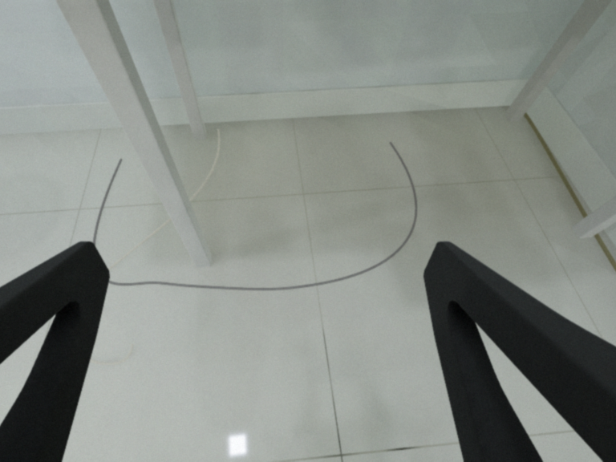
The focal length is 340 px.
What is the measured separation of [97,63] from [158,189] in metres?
0.218

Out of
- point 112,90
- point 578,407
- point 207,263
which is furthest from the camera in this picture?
point 207,263

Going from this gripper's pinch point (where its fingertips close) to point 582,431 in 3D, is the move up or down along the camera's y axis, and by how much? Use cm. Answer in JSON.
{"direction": "down", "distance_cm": 2.1}

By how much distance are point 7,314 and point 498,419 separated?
0.100m

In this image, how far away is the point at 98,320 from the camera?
0.281 feet

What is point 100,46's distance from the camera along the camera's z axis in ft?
1.077

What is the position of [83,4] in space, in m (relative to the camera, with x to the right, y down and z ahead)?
(-0.208, -0.209, 0.294)

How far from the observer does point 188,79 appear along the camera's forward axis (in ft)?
2.724

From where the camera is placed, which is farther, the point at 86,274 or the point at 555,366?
the point at 86,274

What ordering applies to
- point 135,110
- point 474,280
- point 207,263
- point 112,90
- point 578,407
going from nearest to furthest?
point 578,407
point 474,280
point 112,90
point 135,110
point 207,263

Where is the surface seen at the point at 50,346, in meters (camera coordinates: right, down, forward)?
(-0.060, 0.027, 0.074)

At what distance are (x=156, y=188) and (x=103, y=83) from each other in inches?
7.55

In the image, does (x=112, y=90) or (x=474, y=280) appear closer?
(x=474, y=280)

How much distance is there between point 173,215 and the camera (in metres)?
0.594

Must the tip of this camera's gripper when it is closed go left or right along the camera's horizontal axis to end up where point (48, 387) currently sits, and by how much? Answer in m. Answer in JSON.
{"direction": "left", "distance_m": 0.046}

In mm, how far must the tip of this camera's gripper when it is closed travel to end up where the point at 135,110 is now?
398

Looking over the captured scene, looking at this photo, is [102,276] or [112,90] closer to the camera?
[102,276]

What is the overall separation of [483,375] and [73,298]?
96mm

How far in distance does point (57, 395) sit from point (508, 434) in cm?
9.8

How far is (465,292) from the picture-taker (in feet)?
0.252

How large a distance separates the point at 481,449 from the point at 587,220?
3.403 feet

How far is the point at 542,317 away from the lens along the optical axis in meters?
0.060

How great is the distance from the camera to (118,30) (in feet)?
1.121

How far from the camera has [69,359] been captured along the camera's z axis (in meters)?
0.074

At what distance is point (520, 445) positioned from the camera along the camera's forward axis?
7.4 cm

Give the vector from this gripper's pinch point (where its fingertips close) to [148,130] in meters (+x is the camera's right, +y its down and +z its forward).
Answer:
(-0.199, -0.139, 0.335)

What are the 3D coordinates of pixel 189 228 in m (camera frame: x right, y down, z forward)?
(-0.234, -0.004, 0.641)
